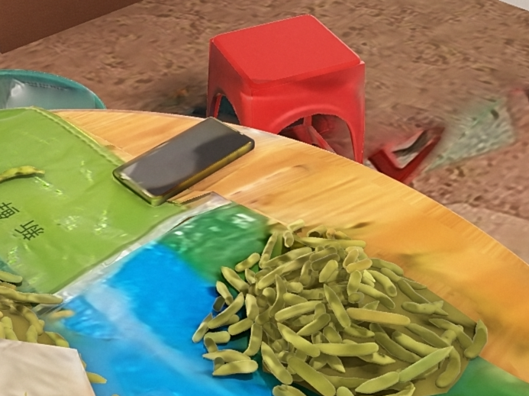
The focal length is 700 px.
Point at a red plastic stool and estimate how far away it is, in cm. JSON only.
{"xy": [287, 73], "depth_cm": 147.2}
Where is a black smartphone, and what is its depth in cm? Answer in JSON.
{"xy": [174, 158], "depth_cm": 80.6}
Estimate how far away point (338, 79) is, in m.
1.499
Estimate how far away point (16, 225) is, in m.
0.751
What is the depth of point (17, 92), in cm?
125.6
